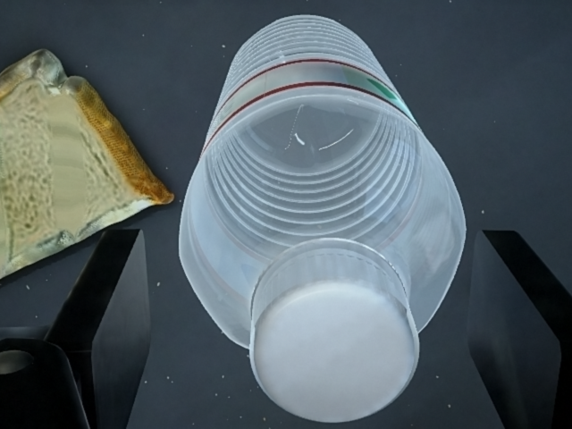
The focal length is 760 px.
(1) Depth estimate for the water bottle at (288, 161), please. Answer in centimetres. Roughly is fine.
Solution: 14
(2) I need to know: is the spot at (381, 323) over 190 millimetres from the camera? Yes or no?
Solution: no
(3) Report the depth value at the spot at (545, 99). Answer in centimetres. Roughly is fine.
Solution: 30
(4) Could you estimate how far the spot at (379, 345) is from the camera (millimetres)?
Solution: 117
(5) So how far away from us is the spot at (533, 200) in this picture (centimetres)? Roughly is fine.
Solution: 32
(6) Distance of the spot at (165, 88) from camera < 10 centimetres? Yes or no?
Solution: no
